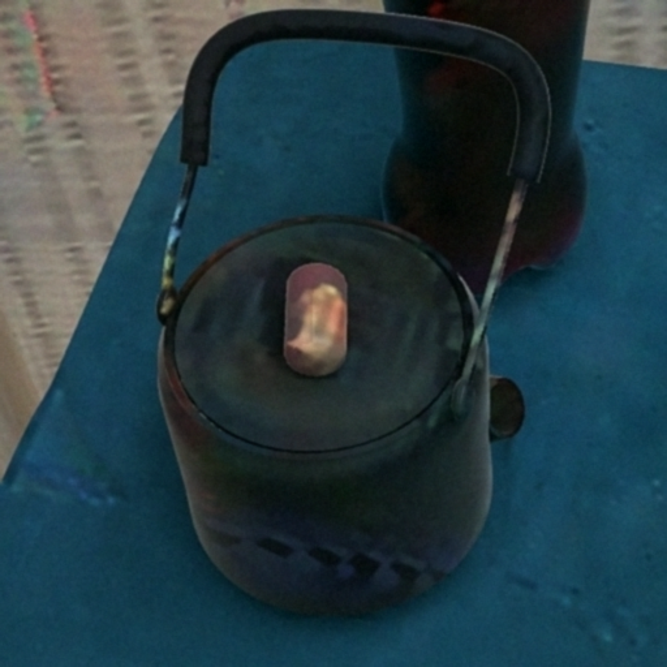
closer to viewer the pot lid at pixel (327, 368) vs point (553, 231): the pot lid at pixel (327, 368)
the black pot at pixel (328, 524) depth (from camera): 377 millimetres
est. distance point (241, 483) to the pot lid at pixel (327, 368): 32 millimetres
